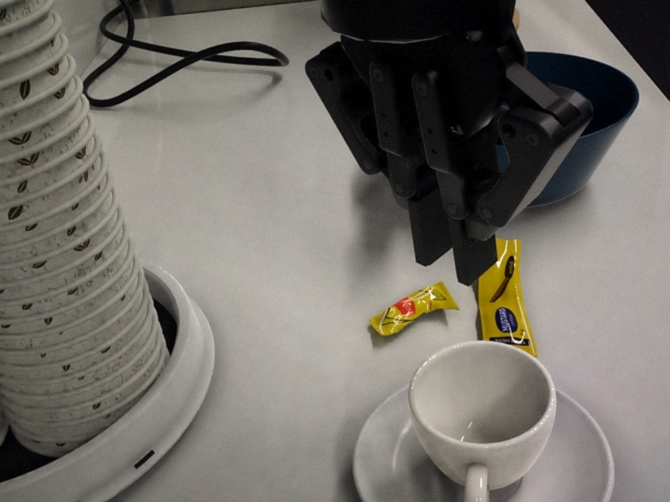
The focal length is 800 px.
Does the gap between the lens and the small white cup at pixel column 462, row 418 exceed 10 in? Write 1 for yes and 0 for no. 1
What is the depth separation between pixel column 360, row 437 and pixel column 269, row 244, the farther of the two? 7.6 in
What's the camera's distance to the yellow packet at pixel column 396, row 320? 18.9 in
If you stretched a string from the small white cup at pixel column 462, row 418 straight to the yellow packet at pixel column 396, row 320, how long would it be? 4.0 in
